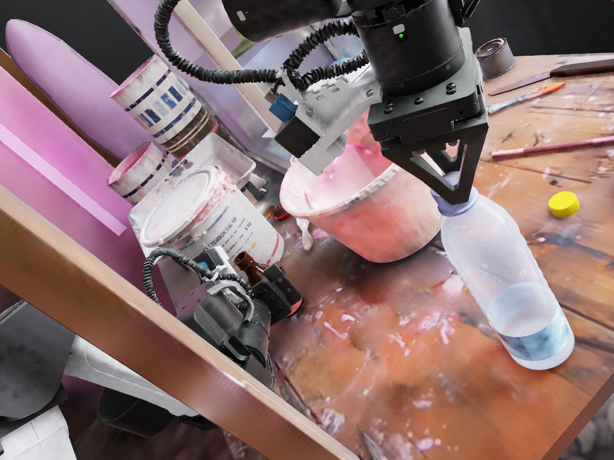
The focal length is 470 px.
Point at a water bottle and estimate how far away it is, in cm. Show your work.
Position in the image: (473, 233)
Edge pixels: (476, 302), (539, 268)
Apparent size = sqrt((539 - 476)**2 + (302 - 268)**2) = 72 px
Physical size ~ 6.0 cm
Distance = focal length * physical size / apparent size = 470 * 6.0 / 72 = 39.2 cm
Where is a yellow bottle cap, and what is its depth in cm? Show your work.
Position in the image: (565, 205)
Edge pixels: (558, 192), (569, 216)
Apparent size = sqrt((569 - 558)**2 + (216 - 192)**2) = 26 px
Physical size ~ 3.3 cm
Distance = focal length * physical size / apparent size = 470 * 3.3 / 26 = 59.7 cm
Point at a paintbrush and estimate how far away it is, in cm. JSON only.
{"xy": [542, 92], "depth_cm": 73.4}
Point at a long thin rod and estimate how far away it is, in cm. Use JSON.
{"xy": [536, 149], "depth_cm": 65.6}
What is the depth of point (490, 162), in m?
0.71
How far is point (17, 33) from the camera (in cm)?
140.8
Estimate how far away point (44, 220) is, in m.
0.32
